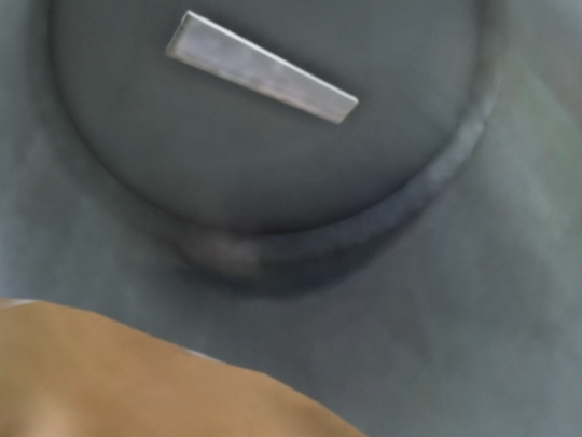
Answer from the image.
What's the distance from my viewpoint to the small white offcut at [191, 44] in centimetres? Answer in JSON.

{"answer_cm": 21.1}

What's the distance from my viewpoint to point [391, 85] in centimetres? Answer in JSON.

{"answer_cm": 22.2}

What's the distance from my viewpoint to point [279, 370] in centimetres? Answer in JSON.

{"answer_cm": 20.8}

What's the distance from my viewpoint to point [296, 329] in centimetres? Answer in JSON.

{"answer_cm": 21.7}

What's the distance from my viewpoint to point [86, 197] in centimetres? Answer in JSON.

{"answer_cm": 22.3}

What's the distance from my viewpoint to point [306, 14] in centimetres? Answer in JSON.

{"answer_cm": 21.4}

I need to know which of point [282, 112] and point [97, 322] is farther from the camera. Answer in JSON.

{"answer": "point [282, 112]"}

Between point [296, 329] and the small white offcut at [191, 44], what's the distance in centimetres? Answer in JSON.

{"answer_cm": 5.8}

